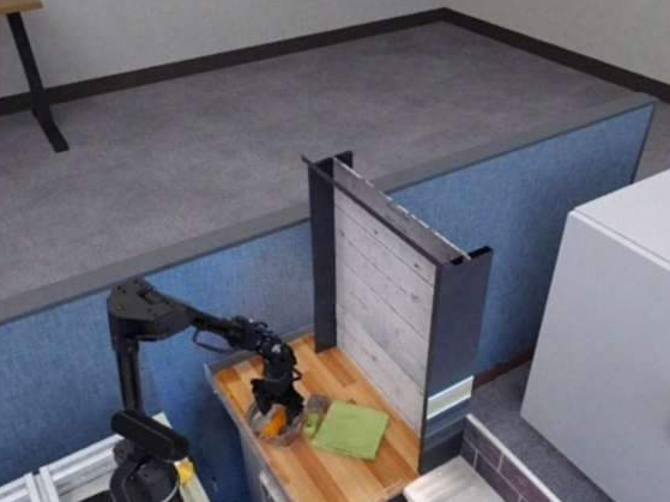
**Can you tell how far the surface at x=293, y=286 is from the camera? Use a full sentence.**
The scene depth at the surface at x=293, y=286 is 131 cm.

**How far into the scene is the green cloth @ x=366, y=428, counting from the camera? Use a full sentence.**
The range from the camera to the green cloth @ x=366, y=428 is 109 cm.

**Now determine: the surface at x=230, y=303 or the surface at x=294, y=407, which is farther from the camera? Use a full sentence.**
Comparing how far the surface at x=230, y=303 and the surface at x=294, y=407 are from the camera, the farther is the surface at x=230, y=303.

